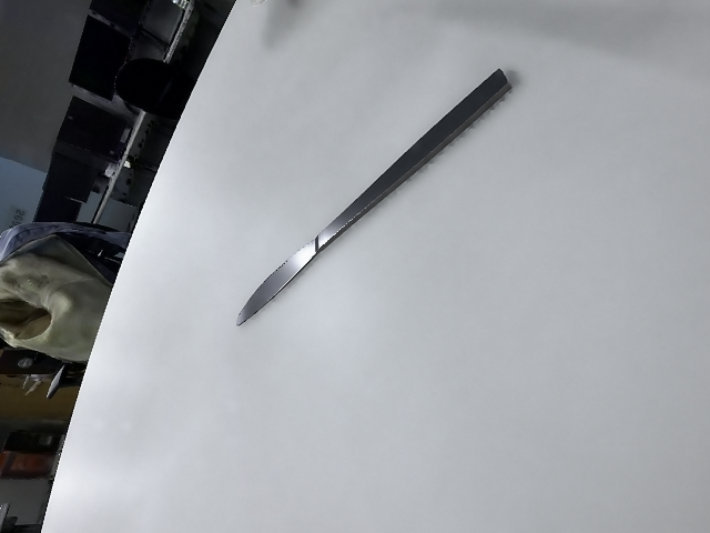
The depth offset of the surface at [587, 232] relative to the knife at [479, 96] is -4.2 centimetres.
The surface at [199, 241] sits 40.1 centimetres from the camera.
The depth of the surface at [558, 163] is 11.4 centimetres.
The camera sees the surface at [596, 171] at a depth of 10.5 centimetres.
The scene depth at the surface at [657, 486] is 7.6 centimetres.
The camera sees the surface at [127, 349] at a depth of 50.8 centimetres.
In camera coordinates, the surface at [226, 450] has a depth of 21.4 centimetres.
